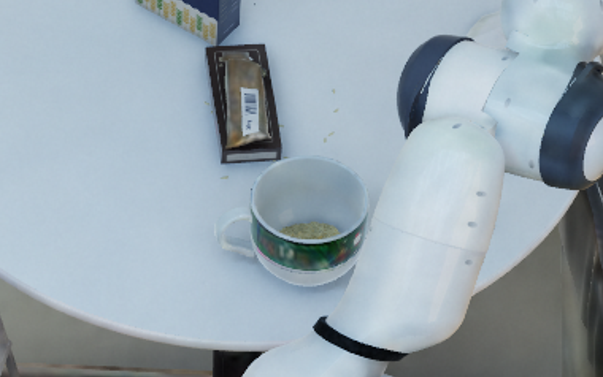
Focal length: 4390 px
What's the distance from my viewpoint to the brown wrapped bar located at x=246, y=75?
It's about 4.59 m away.

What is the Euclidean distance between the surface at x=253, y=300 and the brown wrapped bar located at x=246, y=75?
Looks like 0.28 m.

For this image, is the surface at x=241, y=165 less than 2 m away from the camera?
no

